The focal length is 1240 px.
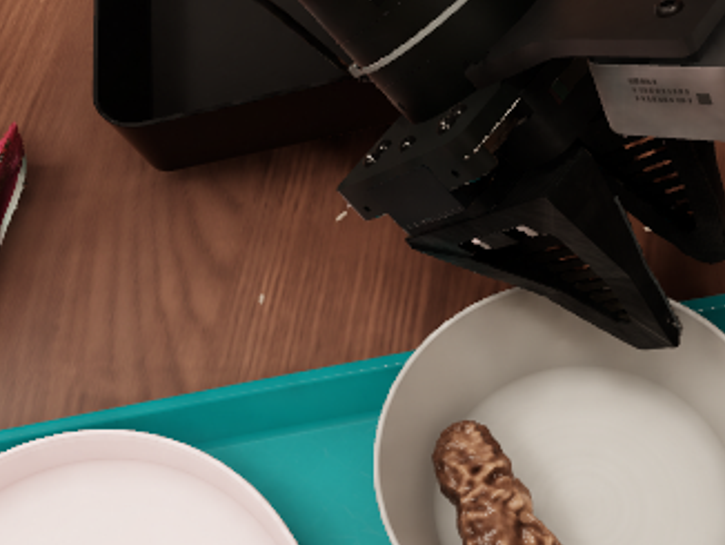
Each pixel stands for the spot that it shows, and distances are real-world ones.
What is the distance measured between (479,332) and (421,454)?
4.5 cm

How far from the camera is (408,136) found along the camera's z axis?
0.351m

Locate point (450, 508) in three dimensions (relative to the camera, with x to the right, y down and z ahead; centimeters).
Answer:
(2.9, 7.9, 42.9)

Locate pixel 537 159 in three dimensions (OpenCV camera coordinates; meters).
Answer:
(0.046, -0.031, 0.340)

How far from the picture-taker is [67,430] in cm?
46.3

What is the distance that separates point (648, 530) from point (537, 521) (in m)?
0.036

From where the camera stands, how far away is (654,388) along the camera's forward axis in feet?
1.416

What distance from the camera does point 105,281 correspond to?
0.519 meters

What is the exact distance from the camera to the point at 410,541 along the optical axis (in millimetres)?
390

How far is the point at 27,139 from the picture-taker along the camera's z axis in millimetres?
570

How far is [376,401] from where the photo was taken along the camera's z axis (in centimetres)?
45.4

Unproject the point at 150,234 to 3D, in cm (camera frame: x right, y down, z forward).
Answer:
(-9.1, -1.6, 52.6)

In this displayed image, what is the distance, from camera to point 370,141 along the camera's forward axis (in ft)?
1.727

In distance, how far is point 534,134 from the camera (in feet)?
1.098

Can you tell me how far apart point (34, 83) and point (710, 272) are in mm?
322

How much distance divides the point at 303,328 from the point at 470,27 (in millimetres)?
180

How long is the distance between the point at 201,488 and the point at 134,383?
0.063 meters
